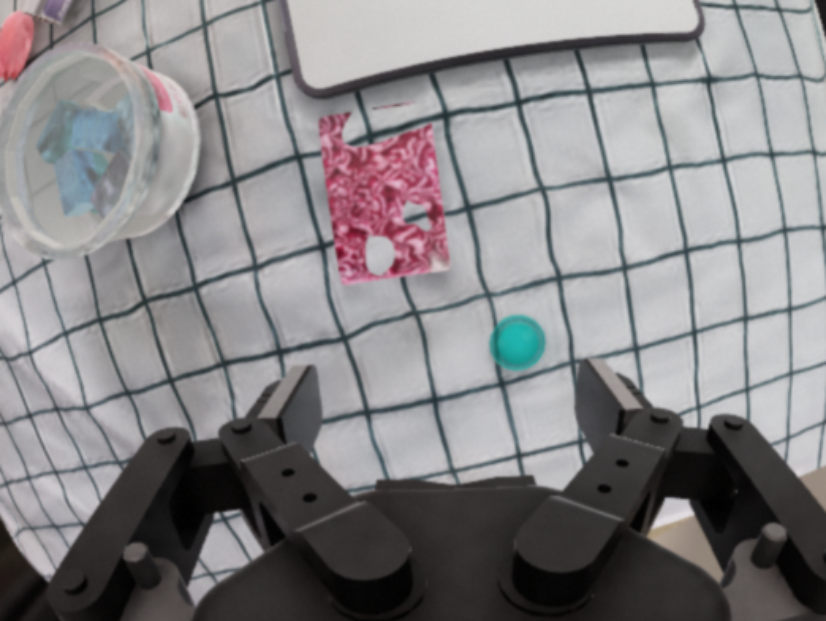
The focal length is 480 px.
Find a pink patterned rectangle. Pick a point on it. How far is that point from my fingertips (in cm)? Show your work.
Where the fingertips would meet: at (448, 383), depth ≈ 15.6 cm
Pink patterned rectangle: at (409, 175), depth ≈ 22.8 cm
Ahead = object depth − fingertip depth = 22.8 − 15.6 = 7.2 cm
Right of the fingertips ≈ -2.0 cm
Down from the fingertips ≈ -9.4 cm
Straight-line distance = √(ahead² + right² + down²) = √(7.2² + (-2.0)² + (-9.4)²) = 12.0 cm
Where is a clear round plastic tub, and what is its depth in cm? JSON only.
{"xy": [166, 176], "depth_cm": 19.4}
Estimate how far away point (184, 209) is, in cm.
22.7
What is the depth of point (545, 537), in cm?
6.2
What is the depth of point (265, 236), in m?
0.235
